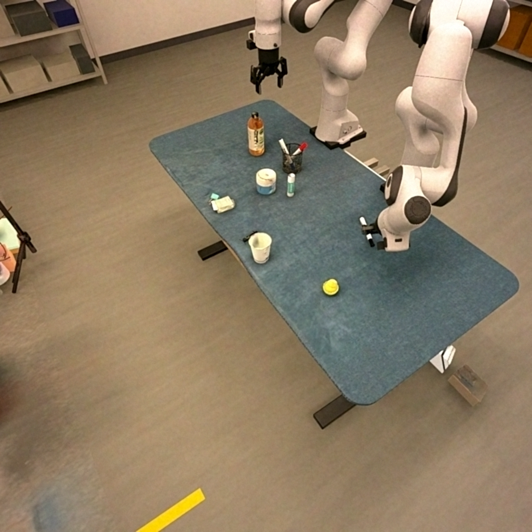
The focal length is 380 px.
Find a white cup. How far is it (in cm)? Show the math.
Pixel: (256, 244)
Edges: (260, 232), (260, 263)
Apparent span = 263 - 232 = 31 px
Physical span ≈ 10.4 cm
Depth = focal length · physical span / apparent span = 380 · 10.4 / 31 = 127.5 cm
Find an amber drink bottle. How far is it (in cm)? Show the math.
Pixel: (255, 142)
Edges: (255, 118), (256, 155)
Apparent span = √((256 - 255)² + (155 - 118)²) = 37 px
Physical span ≈ 16.2 cm
Depth = focal length · physical span / apparent span = 380 · 16.2 / 37 = 166.4 cm
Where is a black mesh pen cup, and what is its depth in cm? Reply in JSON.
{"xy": [287, 169], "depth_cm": 161.8}
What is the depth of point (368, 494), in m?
1.49
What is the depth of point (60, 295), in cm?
214.3
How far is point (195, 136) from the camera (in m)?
1.81
